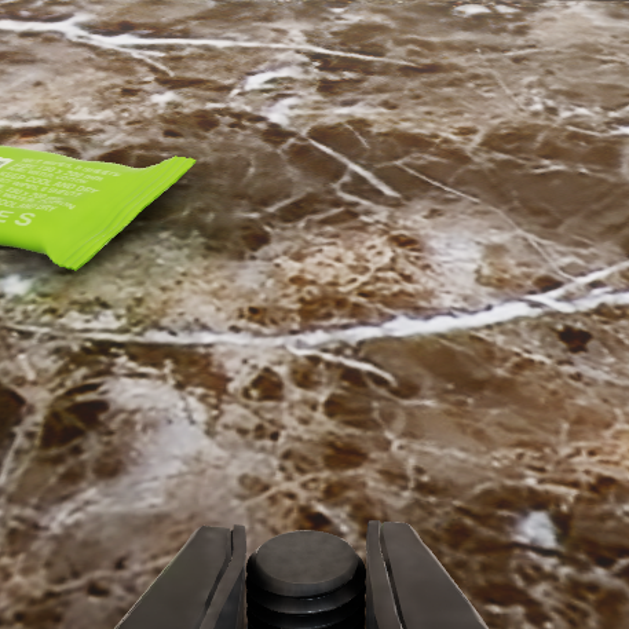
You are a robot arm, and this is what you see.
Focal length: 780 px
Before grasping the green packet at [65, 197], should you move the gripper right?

No.

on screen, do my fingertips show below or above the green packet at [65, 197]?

Below.

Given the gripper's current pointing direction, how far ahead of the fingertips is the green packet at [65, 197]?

13.1 centimeters.

